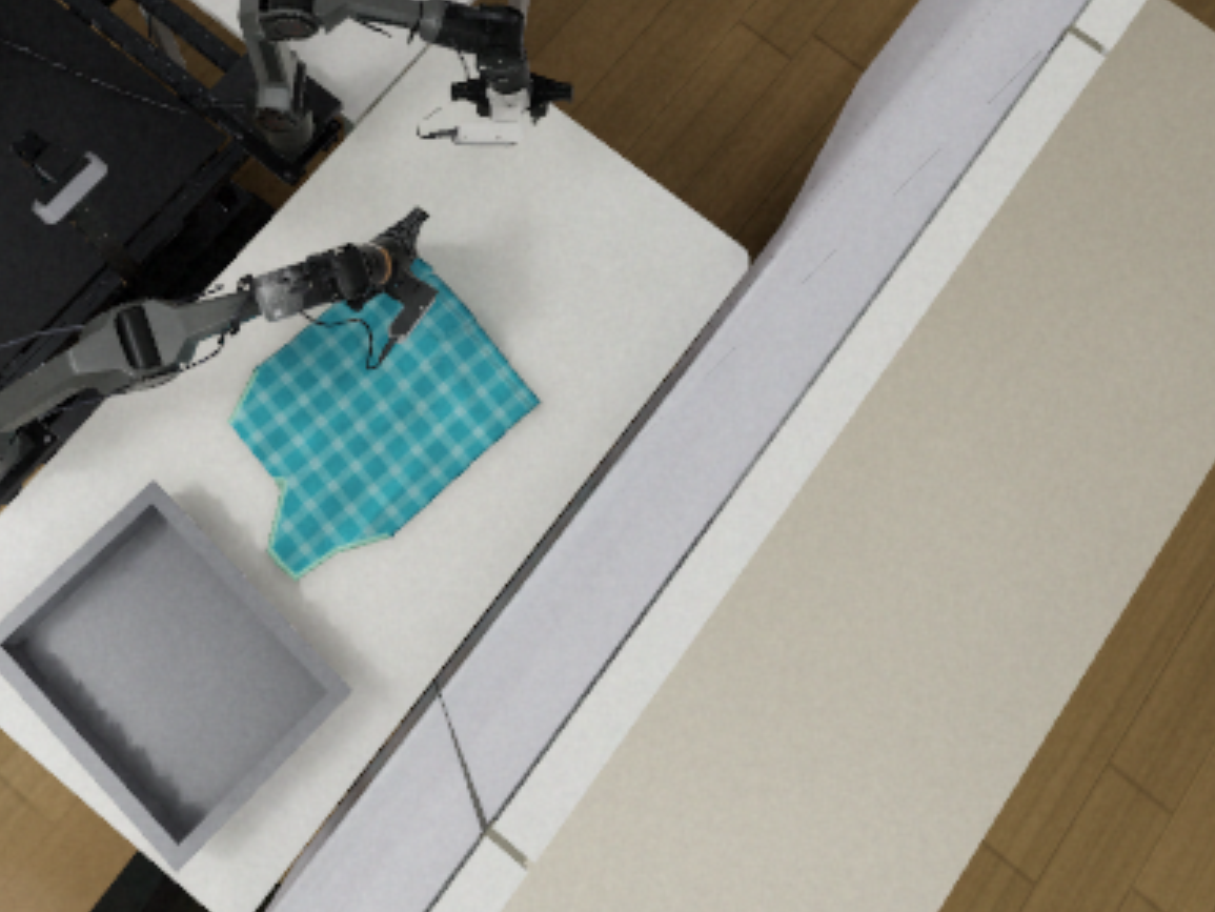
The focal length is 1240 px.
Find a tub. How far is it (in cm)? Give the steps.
Position in the image: (153, 604)
Edges: (60, 564), (264, 781)
Apparent size = √((264 - 60)² + (781 - 564)²) = 298 px
True size ≈ 38.0 cm
Distance = focal length × true size / apparent size = 1240 × 38.0 / 298 = 158.1 cm
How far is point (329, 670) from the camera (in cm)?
158.3
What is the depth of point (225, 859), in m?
1.58
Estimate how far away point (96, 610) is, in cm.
165.6
